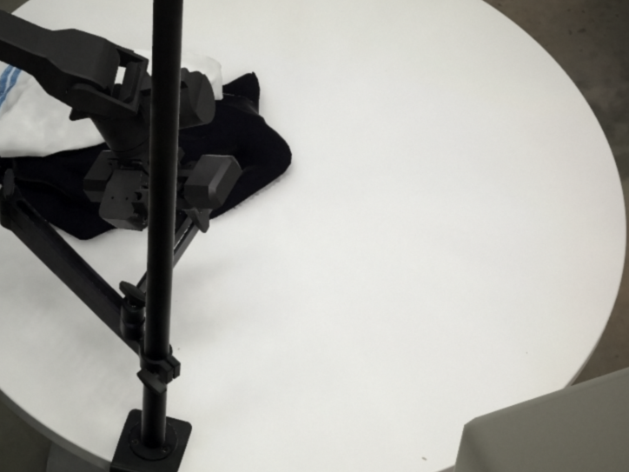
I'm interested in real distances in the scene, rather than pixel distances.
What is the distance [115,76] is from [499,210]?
68.4 centimetres

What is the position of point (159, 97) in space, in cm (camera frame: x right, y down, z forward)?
(-14.6, -13.0, 217.3)

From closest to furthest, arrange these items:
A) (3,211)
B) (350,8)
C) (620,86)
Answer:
(3,211), (350,8), (620,86)

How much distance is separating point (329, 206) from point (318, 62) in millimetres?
242

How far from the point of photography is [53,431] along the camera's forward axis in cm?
268.0

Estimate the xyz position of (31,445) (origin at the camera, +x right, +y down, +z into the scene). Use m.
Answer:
(-0.427, 0.316, 3.484)

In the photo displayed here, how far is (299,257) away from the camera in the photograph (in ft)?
9.38

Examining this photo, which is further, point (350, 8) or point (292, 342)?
point (350, 8)

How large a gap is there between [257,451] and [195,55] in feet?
1.73

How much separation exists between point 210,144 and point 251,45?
24.8cm

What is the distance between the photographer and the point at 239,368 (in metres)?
2.75

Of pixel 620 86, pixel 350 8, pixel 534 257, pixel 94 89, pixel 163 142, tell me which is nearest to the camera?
pixel 163 142

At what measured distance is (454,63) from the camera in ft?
10.09

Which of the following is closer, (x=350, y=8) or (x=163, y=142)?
(x=163, y=142)

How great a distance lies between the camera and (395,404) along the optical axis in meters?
2.74

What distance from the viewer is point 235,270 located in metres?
2.84

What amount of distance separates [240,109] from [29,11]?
1.180ft

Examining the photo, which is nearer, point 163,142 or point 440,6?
point 163,142

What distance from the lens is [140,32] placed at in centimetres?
306.5

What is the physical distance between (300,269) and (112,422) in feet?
1.05

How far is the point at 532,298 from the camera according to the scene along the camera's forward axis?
9.347 ft

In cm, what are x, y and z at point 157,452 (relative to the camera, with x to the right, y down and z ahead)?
(-18.1, 24.9, 265.9)

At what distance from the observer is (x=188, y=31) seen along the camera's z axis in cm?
307.2
